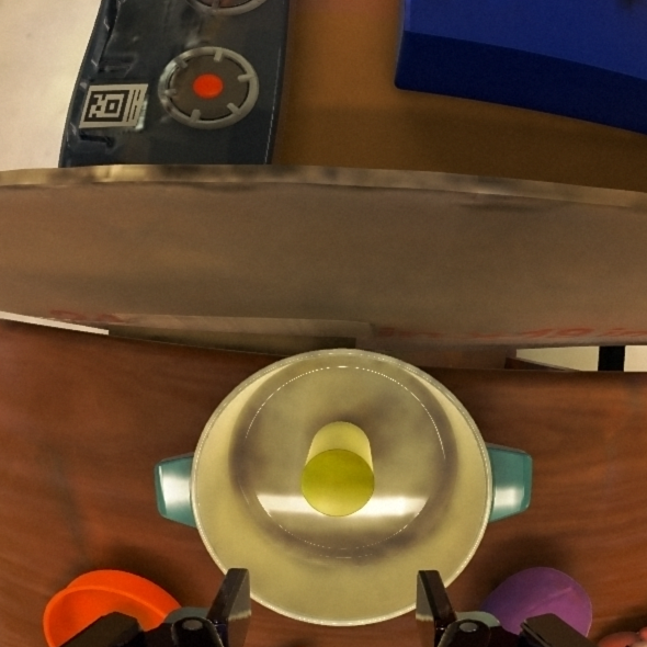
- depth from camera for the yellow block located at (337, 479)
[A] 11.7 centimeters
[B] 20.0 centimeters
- [B]
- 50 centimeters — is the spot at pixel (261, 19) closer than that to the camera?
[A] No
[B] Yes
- [B]
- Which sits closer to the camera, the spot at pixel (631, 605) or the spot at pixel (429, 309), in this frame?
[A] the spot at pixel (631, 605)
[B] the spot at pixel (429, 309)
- [B]
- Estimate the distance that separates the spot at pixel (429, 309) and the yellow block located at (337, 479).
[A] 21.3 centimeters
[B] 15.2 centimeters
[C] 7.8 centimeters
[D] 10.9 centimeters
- [C]
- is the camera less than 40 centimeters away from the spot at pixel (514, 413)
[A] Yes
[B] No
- [A]
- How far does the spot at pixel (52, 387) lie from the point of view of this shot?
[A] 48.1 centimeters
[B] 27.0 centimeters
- [B]
